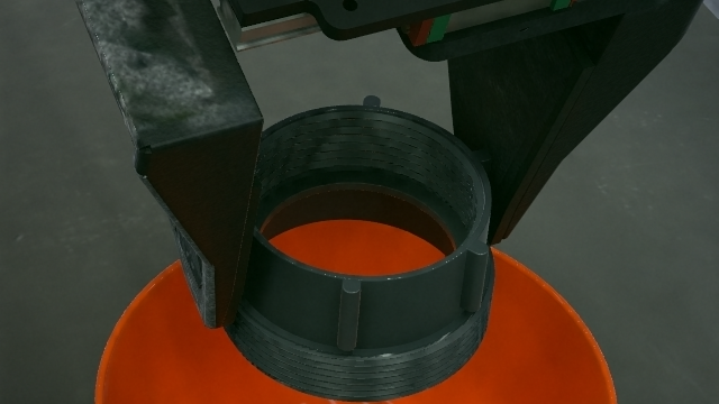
If I'm looking through this camera, how far away is point 89,210 in centimetres? Format: JSON

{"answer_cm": 54.3}

Using depth, how far is the dark grey pipe ring @ 320,174 from point 89,210 in centimetres? Format: JSON

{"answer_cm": 15.2}

Figure out whether the dark grey pipe ring @ 320,174 or point 143,248 is nearer the camera. Format: JSON

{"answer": "dark grey pipe ring @ 320,174"}

Can you tell how far point 53,63 is from the camera in centimetres? Format: JSON

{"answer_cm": 58.9}

Work out how far point 279,54 is from the camera's viewpoint. Use centimetres. Format: JSON

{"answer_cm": 59.9}

What's the z-distance of point 591,394 from the camera in centimetres? Format: JSON

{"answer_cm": 43.4}

How far away from the viewer does point 305,117 sit in centimetres? Format: JSON

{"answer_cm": 39.5}

